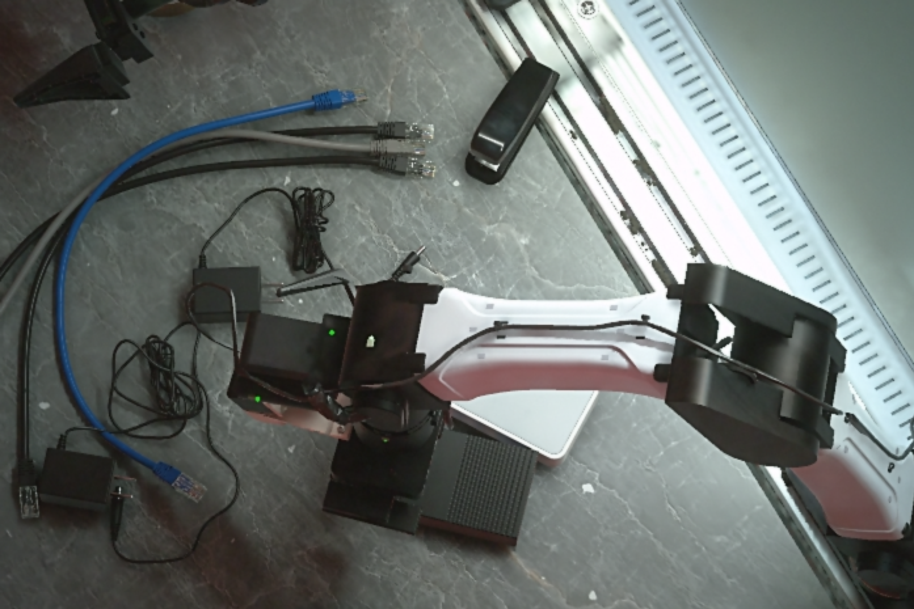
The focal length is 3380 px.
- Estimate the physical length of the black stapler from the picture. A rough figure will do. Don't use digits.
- Ten centimetres
